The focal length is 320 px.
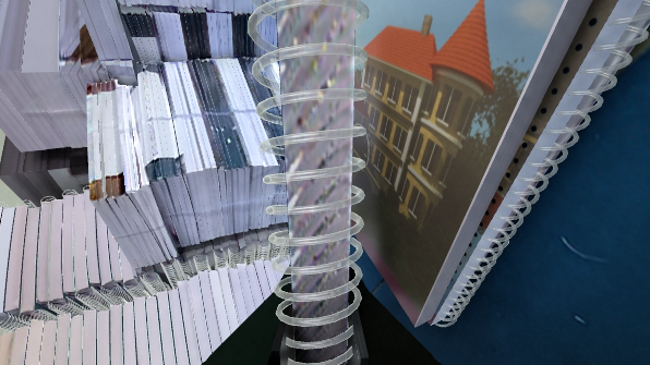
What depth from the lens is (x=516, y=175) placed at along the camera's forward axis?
0.618 ft

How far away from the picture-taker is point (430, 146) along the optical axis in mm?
224

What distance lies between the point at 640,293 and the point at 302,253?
0.195m

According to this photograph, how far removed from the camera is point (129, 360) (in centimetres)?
50.8

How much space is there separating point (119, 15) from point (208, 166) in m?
0.320

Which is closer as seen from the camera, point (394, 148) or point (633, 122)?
point (633, 122)

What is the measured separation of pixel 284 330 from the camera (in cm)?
10.9

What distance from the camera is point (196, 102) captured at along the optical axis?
565mm

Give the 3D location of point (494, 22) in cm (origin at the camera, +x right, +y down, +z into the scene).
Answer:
(8.7, -8.2, 16.5)

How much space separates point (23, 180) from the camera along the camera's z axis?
702mm

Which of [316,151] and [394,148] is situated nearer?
[316,151]

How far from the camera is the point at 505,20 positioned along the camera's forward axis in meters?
0.160

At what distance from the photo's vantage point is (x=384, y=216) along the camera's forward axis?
29.6cm

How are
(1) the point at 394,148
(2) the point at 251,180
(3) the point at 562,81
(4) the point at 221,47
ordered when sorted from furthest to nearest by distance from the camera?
1. (4) the point at 221,47
2. (2) the point at 251,180
3. (1) the point at 394,148
4. (3) the point at 562,81

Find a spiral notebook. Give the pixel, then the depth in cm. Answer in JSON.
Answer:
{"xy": [312, 207], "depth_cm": 8.9}

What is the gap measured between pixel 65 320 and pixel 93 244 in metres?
0.139

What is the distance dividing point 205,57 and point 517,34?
0.630 meters

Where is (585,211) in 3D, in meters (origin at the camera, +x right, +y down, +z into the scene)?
(0.159, 0.018, 0.193)
